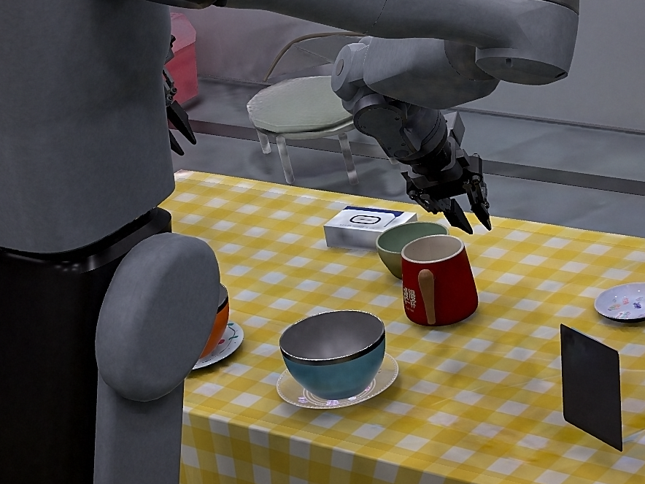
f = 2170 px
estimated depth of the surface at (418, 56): 2.12 meters
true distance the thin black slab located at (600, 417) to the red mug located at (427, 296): 0.39 meters
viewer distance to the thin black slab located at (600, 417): 2.24 meters
